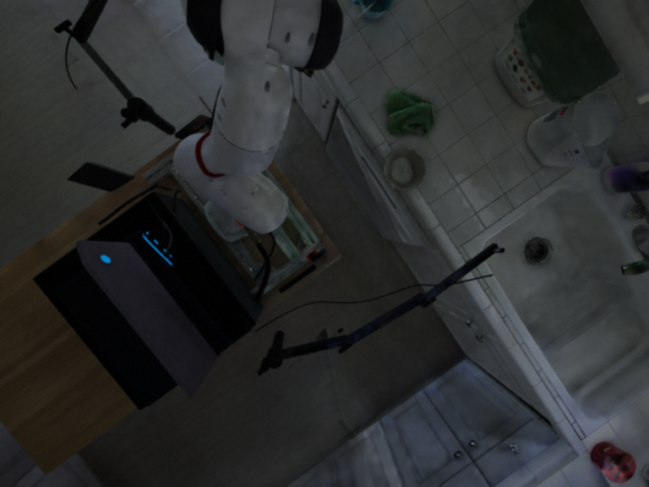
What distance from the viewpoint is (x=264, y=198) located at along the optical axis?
686 millimetres

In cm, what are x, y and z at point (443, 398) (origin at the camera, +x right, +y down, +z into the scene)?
(61.6, 80.4, 183.0)

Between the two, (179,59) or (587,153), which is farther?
(179,59)

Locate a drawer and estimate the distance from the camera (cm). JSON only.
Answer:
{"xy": [534, 436], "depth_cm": 133.5}

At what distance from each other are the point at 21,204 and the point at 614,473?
112.56 inches

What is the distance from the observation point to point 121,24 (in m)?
1.89

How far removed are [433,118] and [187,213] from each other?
80.0 cm

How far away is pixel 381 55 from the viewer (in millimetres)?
1083

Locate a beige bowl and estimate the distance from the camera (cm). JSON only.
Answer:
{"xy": [401, 169], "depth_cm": 109.1}

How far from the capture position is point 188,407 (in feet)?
6.68

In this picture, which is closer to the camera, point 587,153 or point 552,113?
point 587,153

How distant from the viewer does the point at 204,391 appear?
2.04 metres

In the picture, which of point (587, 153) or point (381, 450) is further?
point (381, 450)

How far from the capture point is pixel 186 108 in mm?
1935

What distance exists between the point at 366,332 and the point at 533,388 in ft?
2.23

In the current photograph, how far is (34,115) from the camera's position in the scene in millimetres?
1892

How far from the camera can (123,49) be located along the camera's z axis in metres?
1.90

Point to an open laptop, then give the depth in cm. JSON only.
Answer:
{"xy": [120, 317], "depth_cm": 87.3}

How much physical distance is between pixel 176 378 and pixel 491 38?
1274mm

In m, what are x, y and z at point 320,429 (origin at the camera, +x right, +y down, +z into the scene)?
(-0.023, 1.104, 2.091)

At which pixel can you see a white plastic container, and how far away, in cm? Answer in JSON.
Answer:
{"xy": [572, 133], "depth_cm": 92.8}

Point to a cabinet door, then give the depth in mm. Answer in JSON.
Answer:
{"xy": [438, 456], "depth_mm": 1524}
